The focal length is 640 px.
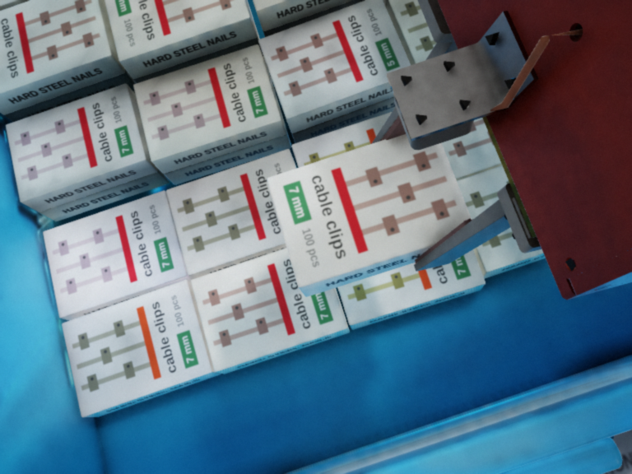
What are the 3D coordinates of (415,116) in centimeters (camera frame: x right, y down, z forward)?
(3.5, -4.2, 22.6)

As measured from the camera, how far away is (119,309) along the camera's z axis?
45.3 cm

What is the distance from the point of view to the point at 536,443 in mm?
217

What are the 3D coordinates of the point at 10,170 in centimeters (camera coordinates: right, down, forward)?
(-22.0, -4.8, 46.3)

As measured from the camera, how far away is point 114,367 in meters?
0.443

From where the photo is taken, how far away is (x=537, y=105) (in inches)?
8.33

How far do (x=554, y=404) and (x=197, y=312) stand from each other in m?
0.280

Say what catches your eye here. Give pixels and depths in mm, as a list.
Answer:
- small white cable clip box [388,225]: 322 mm
- pack [45,179]: 458 mm

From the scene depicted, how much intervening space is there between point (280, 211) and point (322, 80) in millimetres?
158

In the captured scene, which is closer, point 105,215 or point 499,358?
point 499,358

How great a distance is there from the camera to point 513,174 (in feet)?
0.751

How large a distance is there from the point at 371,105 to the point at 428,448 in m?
0.301

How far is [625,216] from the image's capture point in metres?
0.187

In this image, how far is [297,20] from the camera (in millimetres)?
468

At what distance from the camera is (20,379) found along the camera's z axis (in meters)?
0.385

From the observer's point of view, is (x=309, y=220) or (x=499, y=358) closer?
(x=309, y=220)

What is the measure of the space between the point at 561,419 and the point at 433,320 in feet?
0.763

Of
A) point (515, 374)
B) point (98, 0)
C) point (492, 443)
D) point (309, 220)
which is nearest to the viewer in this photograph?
point (492, 443)
